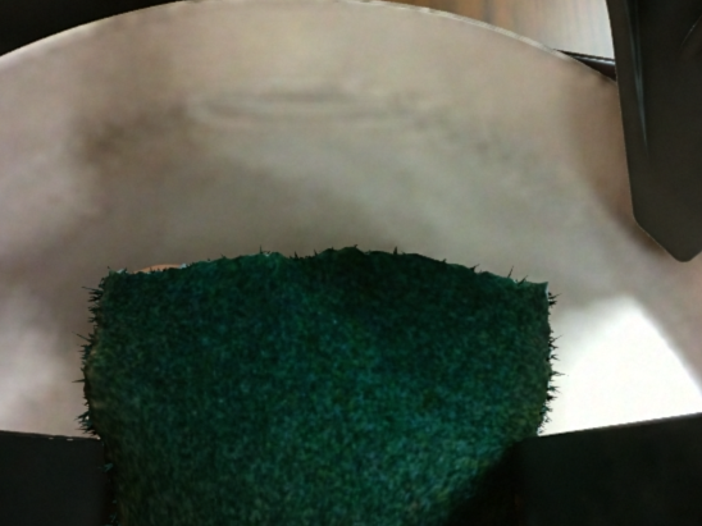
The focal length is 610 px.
**How much further away from here is the surface at (552, 41) than the surface at (387, 478)?**
Approx. 7.6 cm

**How much further away from here is the surface at (182, 211) than the surface at (393, 288)?**
Approx. 4.9 cm

**How much further away from here is the surface at (12, 346) than the surface at (313, 375)?**
Approx. 4.2 cm

